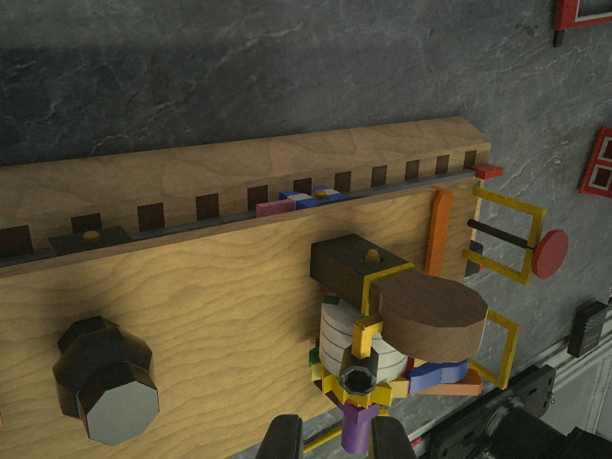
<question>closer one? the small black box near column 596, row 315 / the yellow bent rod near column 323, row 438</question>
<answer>the yellow bent rod</answer>
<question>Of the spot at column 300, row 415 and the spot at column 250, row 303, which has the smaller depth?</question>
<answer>the spot at column 250, row 303</answer>
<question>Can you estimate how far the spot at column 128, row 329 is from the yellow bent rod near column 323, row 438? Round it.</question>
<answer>~11 inches</answer>
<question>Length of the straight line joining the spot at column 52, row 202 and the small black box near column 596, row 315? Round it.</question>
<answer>~24 inches</answer>
